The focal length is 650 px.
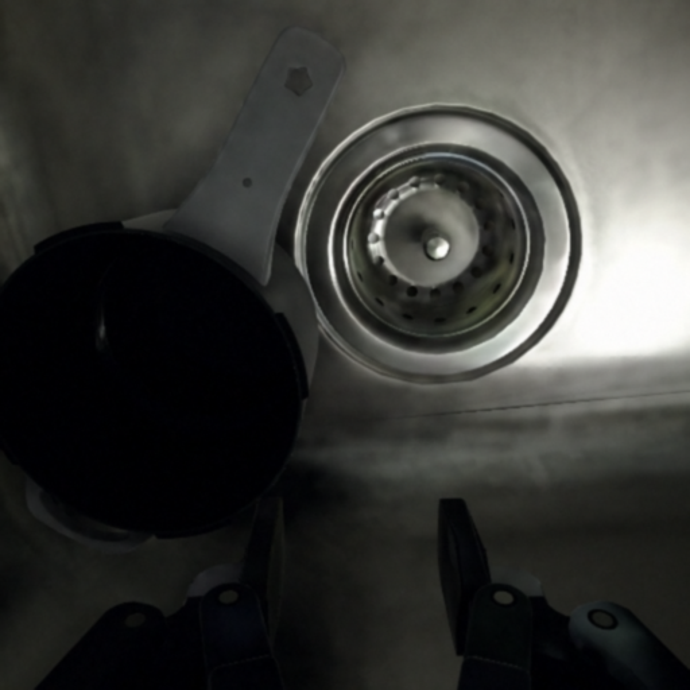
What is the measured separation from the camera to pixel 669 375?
283mm

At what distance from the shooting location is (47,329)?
0.851ft

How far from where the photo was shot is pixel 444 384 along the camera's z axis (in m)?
0.294

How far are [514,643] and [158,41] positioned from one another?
0.244 meters

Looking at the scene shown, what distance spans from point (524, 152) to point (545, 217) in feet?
0.091

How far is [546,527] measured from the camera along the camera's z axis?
0.269 m

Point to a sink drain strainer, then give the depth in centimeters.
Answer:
(437, 225), 30.3 centimeters

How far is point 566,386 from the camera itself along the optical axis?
11.37 inches

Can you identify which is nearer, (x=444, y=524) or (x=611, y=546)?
(x=444, y=524)

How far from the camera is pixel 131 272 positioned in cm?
28.6

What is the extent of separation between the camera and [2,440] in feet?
0.758

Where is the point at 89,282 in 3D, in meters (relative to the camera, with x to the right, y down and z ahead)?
(-0.112, -0.027, 0.282)

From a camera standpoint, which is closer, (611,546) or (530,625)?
(530,625)

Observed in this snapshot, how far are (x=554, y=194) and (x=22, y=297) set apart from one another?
0.208 m

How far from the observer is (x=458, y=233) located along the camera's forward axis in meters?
0.304

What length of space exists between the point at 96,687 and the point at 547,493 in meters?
0.215

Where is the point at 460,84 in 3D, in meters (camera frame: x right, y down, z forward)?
(0.045, -0.102, 0.252)

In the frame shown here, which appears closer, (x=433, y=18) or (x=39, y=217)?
(x=433, y=18)

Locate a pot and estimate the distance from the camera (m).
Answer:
(165, 398), 0.305 m
